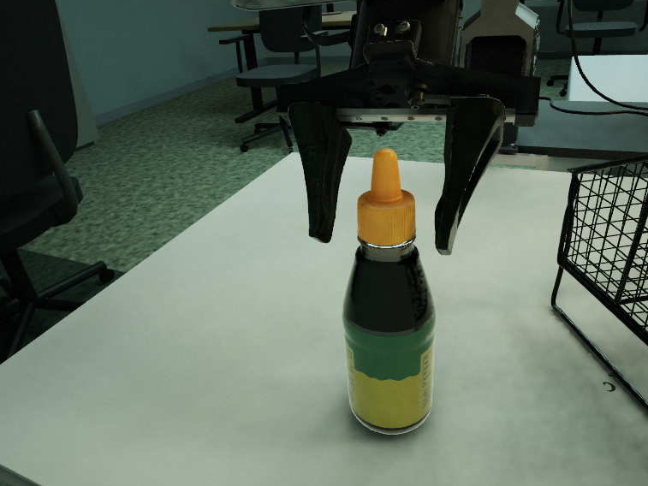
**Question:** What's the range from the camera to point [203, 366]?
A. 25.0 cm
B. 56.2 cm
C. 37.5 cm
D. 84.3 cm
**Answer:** C.

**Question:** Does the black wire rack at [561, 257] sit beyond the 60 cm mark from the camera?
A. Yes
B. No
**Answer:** B.

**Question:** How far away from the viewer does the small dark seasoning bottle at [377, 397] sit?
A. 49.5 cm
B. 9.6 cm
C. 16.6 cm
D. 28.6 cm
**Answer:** D.

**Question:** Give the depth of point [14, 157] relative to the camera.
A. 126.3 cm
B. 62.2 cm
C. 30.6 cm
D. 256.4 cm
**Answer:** A.

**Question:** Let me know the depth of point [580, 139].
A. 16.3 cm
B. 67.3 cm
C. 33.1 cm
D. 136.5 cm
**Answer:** B.

